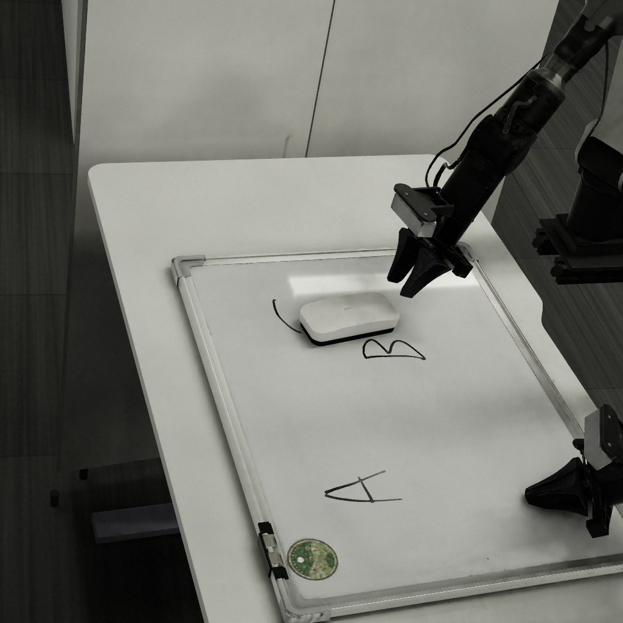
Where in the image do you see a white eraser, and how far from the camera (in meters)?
(327, 316), 1.496 meters

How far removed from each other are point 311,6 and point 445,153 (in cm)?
38.8

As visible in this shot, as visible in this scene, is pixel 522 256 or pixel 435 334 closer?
pixel 435 334

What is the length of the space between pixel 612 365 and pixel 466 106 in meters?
1.075

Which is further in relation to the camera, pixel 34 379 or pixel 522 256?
pixel 522 256

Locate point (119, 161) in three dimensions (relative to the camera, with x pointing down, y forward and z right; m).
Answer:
(-0.234, 1.813, -0.300)

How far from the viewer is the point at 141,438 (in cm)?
223.5

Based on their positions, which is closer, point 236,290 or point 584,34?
point 584,34

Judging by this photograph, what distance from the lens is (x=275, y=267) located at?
160.8 cm

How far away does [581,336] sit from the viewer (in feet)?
9.355

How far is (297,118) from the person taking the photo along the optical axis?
185.9cm

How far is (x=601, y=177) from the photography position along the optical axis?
5.461 ft

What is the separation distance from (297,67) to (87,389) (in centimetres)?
71.5

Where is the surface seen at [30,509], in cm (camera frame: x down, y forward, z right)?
(37.1, 217.7, -52.8)

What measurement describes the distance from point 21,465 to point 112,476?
6.97 inches

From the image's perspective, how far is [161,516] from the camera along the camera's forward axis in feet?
7.140

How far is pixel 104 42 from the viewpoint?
1676mm

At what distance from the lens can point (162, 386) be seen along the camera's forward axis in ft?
4.634
